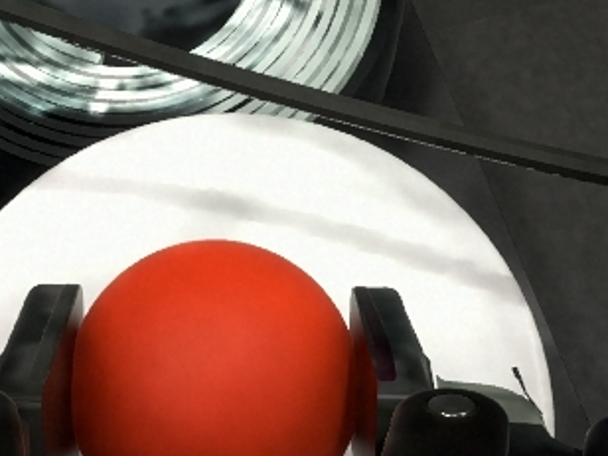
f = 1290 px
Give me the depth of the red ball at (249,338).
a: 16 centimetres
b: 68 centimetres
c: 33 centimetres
a
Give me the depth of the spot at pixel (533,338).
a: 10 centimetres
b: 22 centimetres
b
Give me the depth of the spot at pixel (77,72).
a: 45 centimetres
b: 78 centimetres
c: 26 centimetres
c
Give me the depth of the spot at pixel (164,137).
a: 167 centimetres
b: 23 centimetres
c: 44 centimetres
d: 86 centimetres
b
